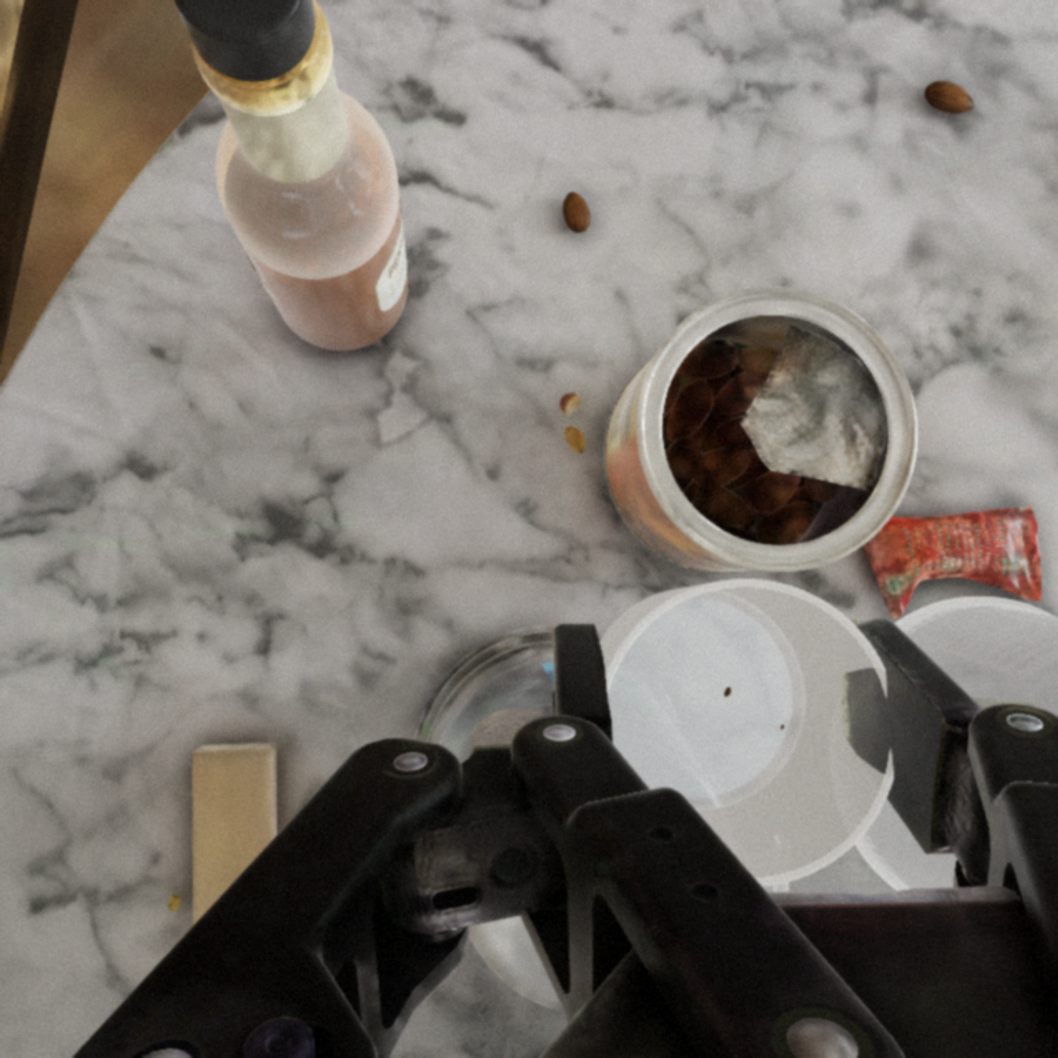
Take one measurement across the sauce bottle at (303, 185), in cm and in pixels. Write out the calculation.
Physical size ≈ 4.4 cm
Opposite edges: (225, 213), (392, 154)
Size in the image = √((392 - 225)² + (213 - 154)²) = 177 px
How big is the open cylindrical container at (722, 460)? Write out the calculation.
Physical size ≈ 9.8 cm
Opposite edges: (606, 429), (917, 429)
Size in the image = 917 - 606 = 311 px
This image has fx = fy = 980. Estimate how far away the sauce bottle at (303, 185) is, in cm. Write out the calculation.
Distance = focal length × physical size / size in the image = 980 × 4.4 / 177 = 24.4 cm
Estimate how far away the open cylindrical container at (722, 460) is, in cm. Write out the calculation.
Distance = focal length × physical size / size in the image = 980 × 9.8 / 311 = 30.9 cm
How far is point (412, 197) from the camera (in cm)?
34.9
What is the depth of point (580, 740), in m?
0.120
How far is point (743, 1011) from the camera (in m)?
0.071
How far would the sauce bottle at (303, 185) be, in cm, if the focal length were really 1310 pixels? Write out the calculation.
Distance = focal length × physical size / size in the image = 1310 × 4.4 / 177 = 32.6 cm
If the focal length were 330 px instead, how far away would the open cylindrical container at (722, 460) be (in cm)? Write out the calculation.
Distance = focal length × physical size / size in the image = 330 × 9.8 / 311 = 10.4 cm
